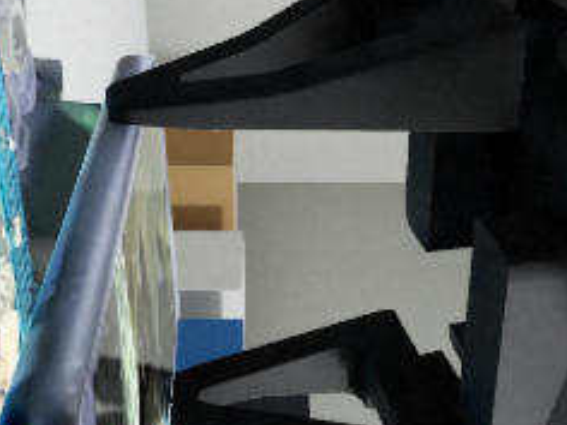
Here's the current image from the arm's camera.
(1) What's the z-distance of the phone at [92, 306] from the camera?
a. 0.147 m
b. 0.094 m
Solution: a.
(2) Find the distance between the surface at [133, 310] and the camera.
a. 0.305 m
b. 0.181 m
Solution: b.
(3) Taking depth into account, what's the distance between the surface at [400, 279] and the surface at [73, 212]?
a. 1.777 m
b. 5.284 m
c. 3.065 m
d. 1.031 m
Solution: d.
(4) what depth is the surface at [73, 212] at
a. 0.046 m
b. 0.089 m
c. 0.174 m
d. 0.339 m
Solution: c.
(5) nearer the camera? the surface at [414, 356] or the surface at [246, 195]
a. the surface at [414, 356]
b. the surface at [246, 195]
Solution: a.
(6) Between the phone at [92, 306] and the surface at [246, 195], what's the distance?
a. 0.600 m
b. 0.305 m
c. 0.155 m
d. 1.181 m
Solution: d.
